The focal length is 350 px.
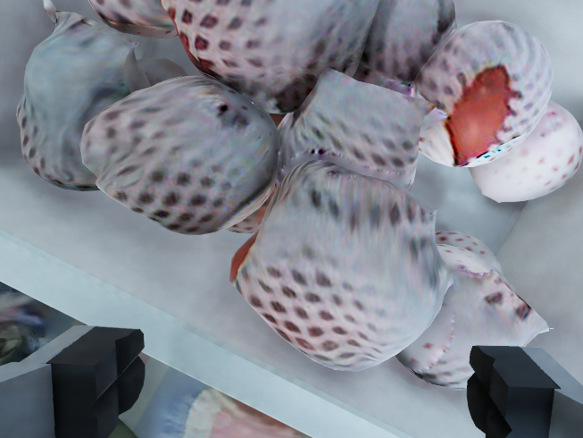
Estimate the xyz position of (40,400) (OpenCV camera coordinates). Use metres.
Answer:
(-0.046, 0.033, 0.073)

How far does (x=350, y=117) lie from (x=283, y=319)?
8.4 centimetres

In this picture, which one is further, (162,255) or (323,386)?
(162,255)

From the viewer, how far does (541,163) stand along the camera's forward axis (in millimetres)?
181

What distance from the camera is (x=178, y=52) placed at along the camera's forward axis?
0.257 metres

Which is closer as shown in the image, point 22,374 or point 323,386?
point 22,374

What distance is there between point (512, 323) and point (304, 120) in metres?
0.128

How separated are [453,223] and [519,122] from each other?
0.116m

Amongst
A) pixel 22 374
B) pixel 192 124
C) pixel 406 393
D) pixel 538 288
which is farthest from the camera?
pixel 538 288

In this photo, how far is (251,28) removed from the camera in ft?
0.420

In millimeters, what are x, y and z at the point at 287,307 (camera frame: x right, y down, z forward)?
(-1, 31, 131)

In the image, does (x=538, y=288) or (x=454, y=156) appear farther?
(x=538, y=288)

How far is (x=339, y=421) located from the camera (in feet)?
0.465

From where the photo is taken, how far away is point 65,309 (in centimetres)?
14.6

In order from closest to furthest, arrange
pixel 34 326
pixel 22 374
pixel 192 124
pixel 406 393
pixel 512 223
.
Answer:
pixel 22 374 < pixel 192 124 < pixel 406 393 < pixel 512 223 < pixel 34 326

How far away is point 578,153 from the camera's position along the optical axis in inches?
7.10

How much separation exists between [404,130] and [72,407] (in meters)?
0.134

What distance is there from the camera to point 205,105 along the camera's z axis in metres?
0.145

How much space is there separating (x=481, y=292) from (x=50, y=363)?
0.514 ft

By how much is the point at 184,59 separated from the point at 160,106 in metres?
0.138

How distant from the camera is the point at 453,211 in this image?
10.02 inches

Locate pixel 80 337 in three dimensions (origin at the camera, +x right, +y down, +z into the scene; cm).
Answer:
(-4.5, 2.5, 8.3)

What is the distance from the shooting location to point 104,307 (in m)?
0.144
